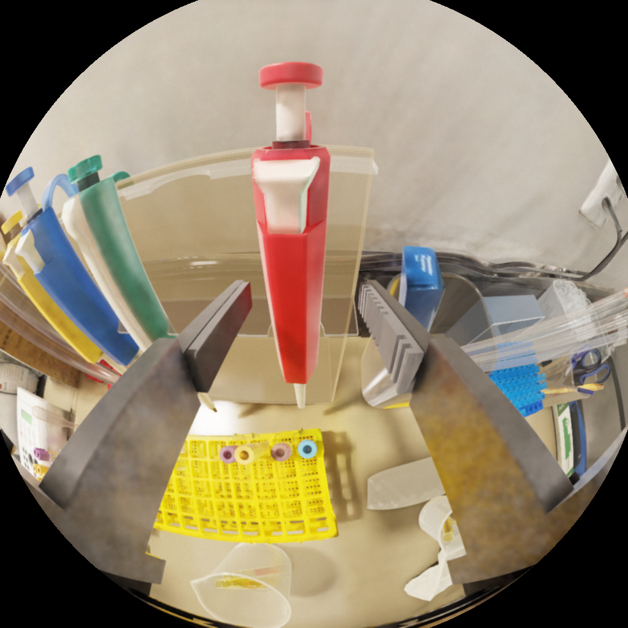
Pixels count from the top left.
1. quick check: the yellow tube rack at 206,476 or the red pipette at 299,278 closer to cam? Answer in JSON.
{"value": "red pipette"}
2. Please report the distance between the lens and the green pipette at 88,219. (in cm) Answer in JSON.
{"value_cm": 5.7}
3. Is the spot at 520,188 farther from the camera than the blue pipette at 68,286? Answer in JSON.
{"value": true}
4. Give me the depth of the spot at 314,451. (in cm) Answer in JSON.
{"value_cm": 15.8}
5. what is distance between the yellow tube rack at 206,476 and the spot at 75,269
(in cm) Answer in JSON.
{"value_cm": 22.2}
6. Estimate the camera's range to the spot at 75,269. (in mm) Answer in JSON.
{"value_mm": 78}
